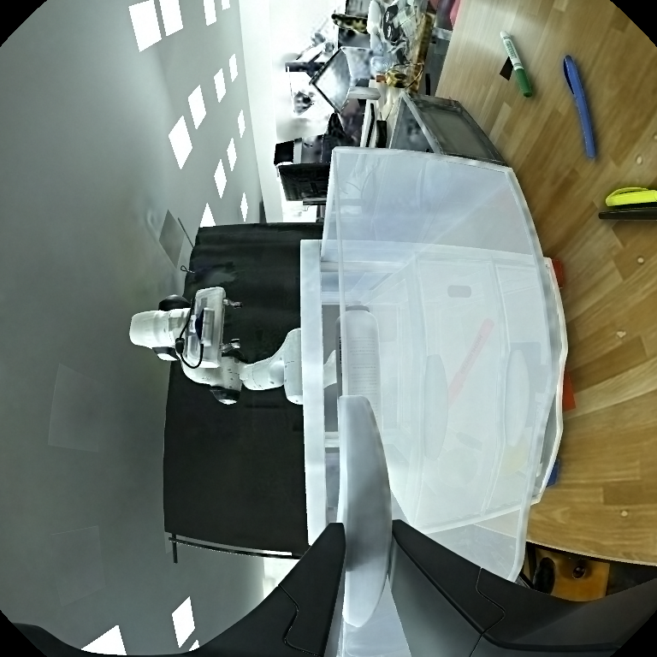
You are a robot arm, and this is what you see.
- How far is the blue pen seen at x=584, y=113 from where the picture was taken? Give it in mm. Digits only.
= 173
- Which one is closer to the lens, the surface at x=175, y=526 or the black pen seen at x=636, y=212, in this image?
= black pen seen at x=636, y=212
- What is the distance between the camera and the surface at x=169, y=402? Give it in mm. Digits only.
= 1202
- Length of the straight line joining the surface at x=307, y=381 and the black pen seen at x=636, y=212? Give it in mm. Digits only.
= 331
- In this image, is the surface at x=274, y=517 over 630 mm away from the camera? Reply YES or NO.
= YES
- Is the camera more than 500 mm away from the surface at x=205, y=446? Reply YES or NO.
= YES
